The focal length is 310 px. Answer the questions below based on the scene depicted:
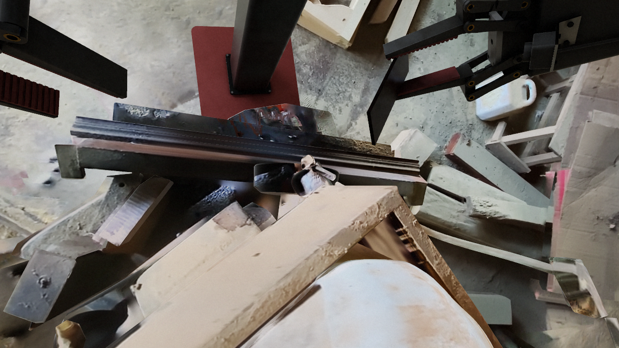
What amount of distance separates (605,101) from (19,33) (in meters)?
2.156

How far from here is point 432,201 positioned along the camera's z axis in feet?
5.274

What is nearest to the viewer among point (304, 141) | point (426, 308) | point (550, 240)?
point (426, 308)

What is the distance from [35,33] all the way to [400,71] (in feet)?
1.007

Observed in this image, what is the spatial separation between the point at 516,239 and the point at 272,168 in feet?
6.215

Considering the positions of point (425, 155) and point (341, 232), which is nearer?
point (341, 232)

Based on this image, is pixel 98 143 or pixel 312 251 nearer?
pixel 312 251

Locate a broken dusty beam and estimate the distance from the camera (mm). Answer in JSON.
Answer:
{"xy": [452, 182], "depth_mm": 1646}

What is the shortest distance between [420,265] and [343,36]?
155.8 cm

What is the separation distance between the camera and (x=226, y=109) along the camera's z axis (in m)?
1.434

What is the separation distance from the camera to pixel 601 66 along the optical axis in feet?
5.170

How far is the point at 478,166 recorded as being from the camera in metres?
1.797

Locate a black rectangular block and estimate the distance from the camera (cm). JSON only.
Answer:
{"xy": [390, 91], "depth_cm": 32.7}

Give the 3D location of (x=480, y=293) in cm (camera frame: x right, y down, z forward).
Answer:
(96.1, 67.1, 174.3)

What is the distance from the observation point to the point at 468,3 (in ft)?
0.910

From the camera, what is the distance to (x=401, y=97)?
35.9 centimetres

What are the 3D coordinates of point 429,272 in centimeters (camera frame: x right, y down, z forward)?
(7.9, 6.5, 20.5)

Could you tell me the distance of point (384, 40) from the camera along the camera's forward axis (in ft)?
5.800

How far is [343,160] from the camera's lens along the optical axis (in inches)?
17.48
